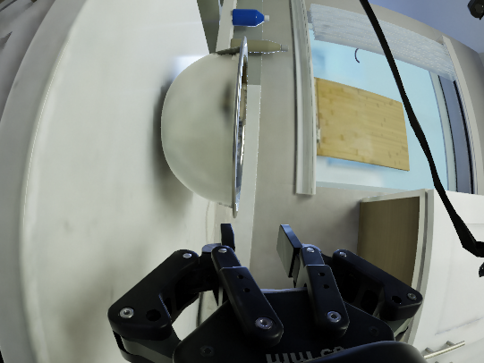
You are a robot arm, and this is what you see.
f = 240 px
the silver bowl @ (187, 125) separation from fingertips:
0.10 metres
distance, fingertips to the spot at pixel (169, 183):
0.13 metres
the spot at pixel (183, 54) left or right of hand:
left
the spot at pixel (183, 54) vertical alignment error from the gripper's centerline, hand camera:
0.17 metres up
